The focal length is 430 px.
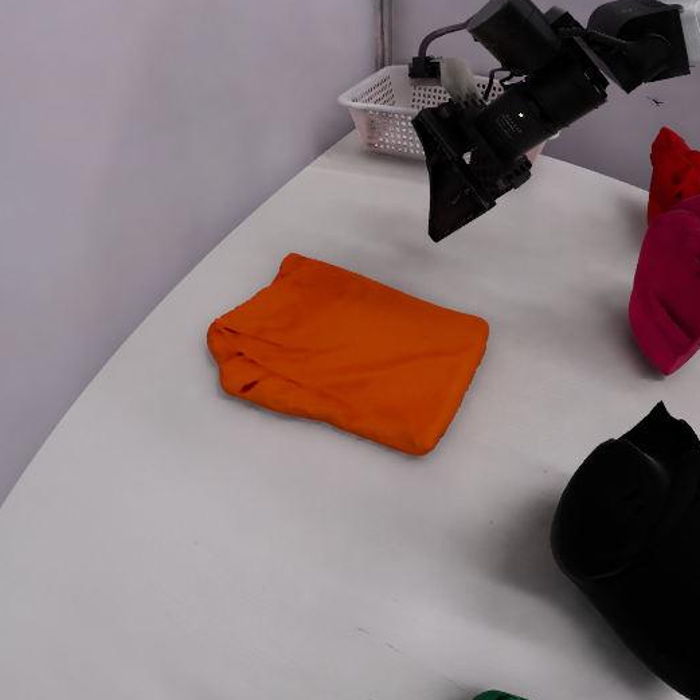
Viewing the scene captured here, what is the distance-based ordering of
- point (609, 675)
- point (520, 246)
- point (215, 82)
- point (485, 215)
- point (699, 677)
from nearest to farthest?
point (699, 677)
point (609, 675)
point (215, 82)
point (520, 246)
point (485, 215)

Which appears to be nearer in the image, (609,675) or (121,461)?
(609,675)

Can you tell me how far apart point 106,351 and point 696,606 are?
0.60 m

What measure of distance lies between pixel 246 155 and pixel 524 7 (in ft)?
1.42

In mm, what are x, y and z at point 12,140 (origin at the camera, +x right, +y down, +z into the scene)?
(-298, -182, 269)

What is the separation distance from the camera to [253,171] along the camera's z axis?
592mm

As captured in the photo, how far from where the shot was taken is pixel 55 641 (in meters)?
0.26

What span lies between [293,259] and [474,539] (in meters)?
0.35

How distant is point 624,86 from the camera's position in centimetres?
23.9

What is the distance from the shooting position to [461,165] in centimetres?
33.0

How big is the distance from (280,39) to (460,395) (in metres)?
0.54

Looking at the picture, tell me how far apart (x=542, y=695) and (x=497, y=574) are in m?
0.11

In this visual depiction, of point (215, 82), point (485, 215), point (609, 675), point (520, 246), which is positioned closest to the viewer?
point (609, 675)

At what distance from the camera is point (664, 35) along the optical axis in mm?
199

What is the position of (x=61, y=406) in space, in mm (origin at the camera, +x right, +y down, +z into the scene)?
(-335, 63, 422)

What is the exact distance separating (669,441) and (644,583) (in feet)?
0.30

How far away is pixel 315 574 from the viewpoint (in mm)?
307

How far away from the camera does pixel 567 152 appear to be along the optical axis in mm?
726

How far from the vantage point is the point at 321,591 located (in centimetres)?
29.9

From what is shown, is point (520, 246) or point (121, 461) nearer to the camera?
point (121, 461)

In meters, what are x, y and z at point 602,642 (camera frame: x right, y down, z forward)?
(0.195, 0.232, 0.245)

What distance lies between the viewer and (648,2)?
7.99 inches
